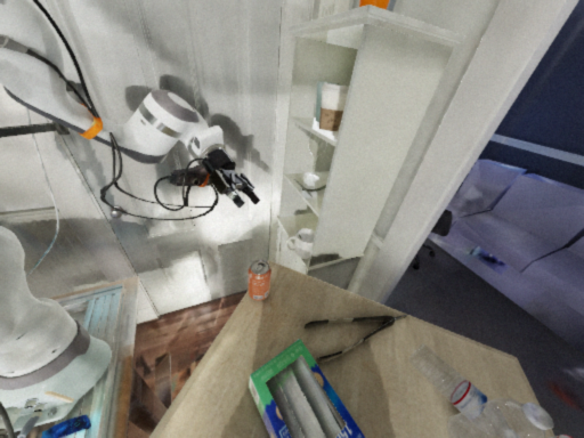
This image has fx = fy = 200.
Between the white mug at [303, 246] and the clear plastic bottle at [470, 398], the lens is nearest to the clear plastic bottle.
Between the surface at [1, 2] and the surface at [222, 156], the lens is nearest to the surface at [1, 2].
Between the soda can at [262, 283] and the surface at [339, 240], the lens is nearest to the soda can at [262, 283].
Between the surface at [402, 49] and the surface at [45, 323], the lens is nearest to the surface at [45, 323].
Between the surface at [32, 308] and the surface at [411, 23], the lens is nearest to the surface at [32, 308].
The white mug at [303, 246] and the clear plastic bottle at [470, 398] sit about 570 mm from each other.
